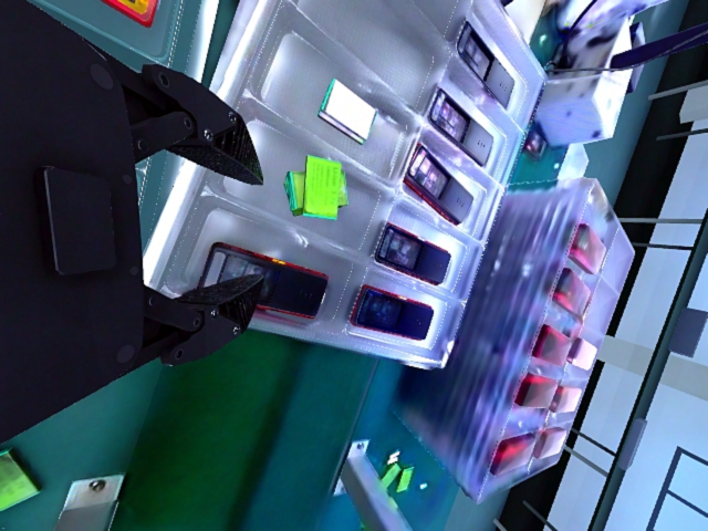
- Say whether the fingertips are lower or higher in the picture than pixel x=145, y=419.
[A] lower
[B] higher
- B
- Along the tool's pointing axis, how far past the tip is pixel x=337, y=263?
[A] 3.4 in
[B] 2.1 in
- A
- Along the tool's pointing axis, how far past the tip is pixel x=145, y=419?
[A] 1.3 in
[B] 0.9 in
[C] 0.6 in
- A
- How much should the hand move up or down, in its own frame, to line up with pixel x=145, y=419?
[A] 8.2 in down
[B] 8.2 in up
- A
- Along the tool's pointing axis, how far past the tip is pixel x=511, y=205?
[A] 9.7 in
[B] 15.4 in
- A
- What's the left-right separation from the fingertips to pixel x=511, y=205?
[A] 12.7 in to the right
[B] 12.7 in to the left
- A
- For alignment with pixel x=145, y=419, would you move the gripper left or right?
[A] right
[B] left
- B
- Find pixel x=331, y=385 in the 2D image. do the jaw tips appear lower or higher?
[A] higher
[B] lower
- A
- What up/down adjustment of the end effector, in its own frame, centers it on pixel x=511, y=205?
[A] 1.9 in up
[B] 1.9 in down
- A
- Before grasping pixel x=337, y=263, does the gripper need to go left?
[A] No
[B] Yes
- A
